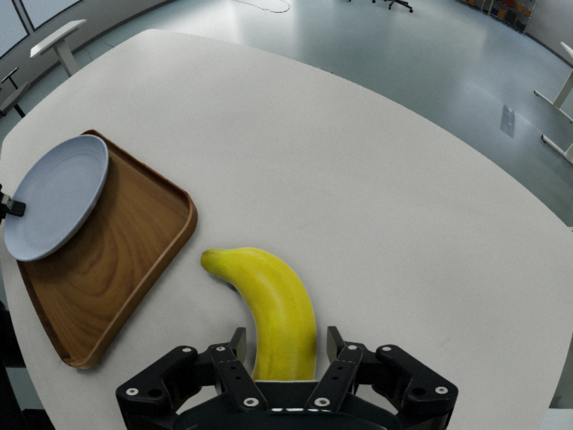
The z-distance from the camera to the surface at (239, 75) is 38.1 cm.
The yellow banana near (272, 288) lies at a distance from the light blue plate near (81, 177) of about 30.0 cm.
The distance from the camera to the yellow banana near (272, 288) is 17.5 cm.
